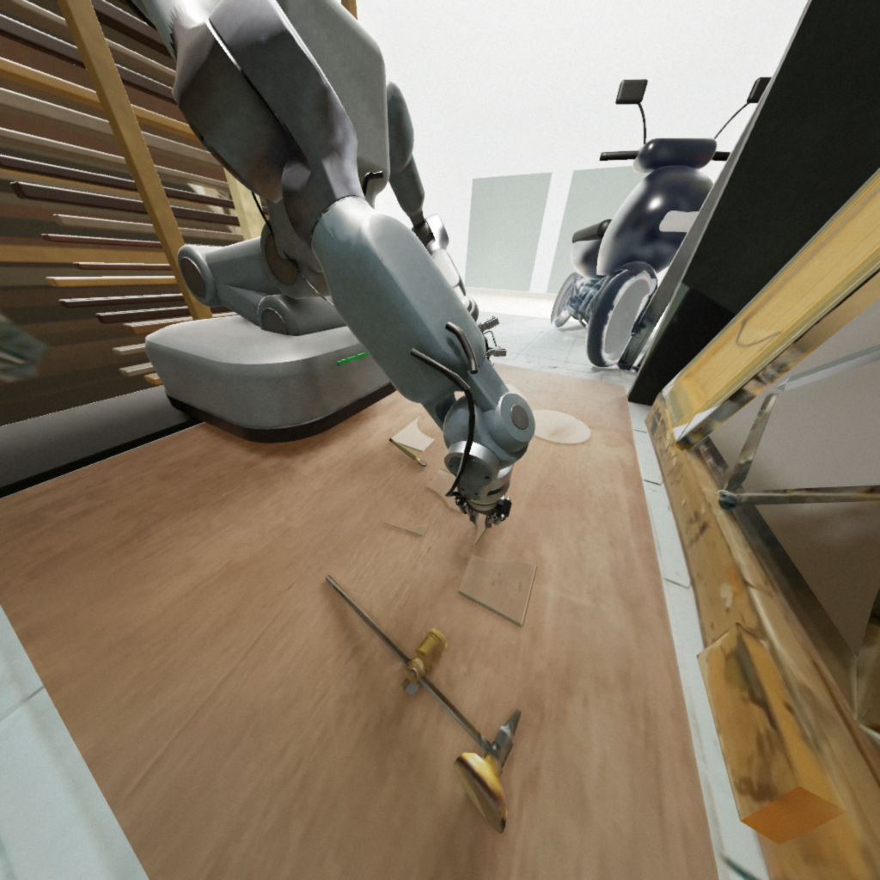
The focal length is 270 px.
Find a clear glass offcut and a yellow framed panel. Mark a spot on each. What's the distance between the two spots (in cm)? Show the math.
Clear glass offcut: at (490, 592), depth ≈ 43.1 cm
Yellow framed panel: at (785, 322), depth ≈ 55.4 cm
Gap in the image plane ≈ 80.1 cm
Depth gap = 55.4 - 43.1 = 12.3 cm
Distance = √(gap in the image plane² + depth gap²) = √(80.1² + 12.3²) = 81.0 cm
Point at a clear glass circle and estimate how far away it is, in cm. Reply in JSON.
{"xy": [577, 431], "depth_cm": 87.7}
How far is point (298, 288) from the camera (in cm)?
61.2
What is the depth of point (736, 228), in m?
0.80
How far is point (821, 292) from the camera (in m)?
0.51
